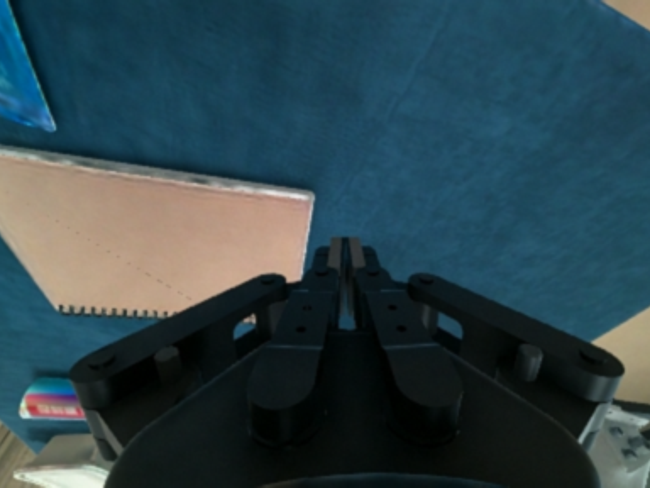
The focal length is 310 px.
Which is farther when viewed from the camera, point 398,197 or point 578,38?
point 398,197

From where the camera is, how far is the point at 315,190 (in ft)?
0.71

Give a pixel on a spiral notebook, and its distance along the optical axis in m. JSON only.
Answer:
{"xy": [148, 227], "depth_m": 0.231}

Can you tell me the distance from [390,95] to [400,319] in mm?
142

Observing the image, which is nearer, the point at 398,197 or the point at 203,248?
the point at 398,197

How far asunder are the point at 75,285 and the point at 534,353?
0.32m

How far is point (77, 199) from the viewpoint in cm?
21.6

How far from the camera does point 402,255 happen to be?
0.26 metres

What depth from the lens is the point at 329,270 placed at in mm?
114

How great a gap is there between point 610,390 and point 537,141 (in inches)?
6.86

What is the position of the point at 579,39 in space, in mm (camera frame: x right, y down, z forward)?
(132, -105, 152)

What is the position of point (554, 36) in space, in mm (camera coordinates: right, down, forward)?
(118, -106, 151)

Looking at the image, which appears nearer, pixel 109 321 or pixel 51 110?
pixel 51 110

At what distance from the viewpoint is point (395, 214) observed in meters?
0.23

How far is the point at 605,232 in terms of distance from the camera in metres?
0.24

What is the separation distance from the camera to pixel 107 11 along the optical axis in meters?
0.15

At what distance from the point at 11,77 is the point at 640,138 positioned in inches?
14.11

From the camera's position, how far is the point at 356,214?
231 millimetres
